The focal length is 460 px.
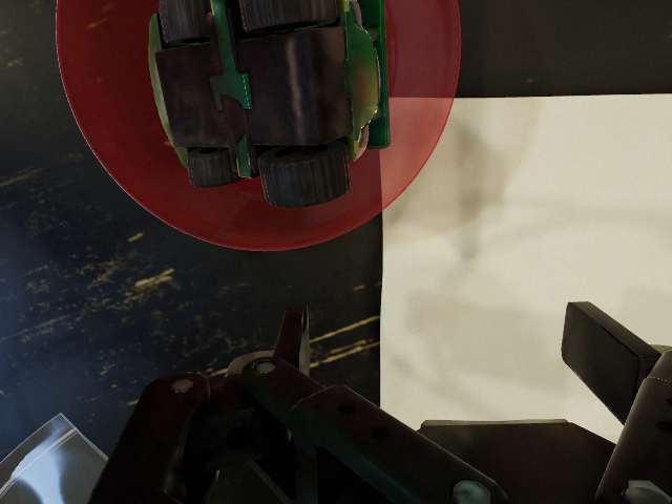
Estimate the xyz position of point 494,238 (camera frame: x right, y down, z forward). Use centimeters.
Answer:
(6.9, -0.6, 20.0)

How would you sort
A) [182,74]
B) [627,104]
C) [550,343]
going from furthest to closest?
[550,343]
[627,104]
[182,74]

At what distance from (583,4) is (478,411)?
180 mm

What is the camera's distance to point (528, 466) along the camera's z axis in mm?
81

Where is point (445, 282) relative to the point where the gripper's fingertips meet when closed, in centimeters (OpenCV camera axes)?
(1.5, -0.9, 3.7)

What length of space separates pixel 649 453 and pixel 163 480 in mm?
79

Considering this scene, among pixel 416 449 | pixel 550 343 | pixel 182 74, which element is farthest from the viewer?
pixel 550 343

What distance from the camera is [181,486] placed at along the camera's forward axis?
0.086 m

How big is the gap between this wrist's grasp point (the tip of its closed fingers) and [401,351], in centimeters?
5.1

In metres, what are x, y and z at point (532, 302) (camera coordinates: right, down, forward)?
(0.089, 0.023, 0.209)

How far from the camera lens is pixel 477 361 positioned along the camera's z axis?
0.216 metres

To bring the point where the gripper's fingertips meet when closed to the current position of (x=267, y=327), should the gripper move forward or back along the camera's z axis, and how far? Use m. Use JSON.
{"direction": "forward", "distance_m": 0.047}

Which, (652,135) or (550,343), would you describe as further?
(550,343)

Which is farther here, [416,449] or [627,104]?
[627,104]

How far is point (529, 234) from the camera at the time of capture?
0.200 m

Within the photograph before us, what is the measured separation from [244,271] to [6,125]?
0.373 feet

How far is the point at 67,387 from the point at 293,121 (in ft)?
0.593

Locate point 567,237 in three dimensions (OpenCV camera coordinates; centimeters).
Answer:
(10.1, -0.6, 20.1)

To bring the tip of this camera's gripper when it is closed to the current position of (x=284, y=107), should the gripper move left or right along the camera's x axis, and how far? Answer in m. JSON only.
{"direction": "left", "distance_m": 0.049}

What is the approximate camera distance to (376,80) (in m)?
0.136

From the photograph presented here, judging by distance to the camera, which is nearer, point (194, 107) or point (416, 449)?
point (416, 449)

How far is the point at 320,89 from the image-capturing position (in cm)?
12.9

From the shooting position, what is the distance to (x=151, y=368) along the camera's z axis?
22.1cm

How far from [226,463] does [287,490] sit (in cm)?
1.5

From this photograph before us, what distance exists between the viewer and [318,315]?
21.3 cm

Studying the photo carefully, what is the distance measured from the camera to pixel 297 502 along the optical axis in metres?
0.097

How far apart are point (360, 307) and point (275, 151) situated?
9.1cm
